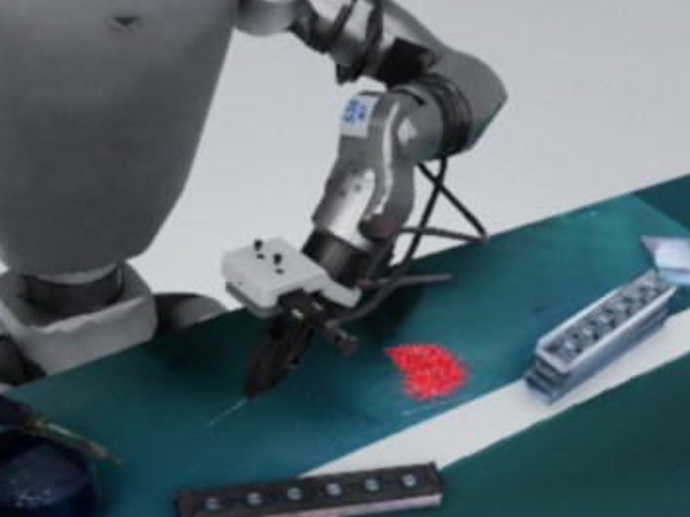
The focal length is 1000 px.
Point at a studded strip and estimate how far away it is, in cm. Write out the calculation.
Position in the image: (350, 484)
Opposite edges: (176, 513), (443, 483)
Size in pixels = √((443 - 176)² + (513 - 483)²) = 269 px
Actual size ≈ 20.0 cm
Distance = focal length · actual size / size in pixels = 1000 · 20.0 / 269 = 74.3 cm
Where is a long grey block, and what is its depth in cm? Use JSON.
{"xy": [636, 298], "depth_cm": 95.5}
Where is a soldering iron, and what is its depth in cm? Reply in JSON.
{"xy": [6, 411], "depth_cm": 62.3}
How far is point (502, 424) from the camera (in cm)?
86.4
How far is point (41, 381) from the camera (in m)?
0.81
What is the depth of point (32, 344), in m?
0.90
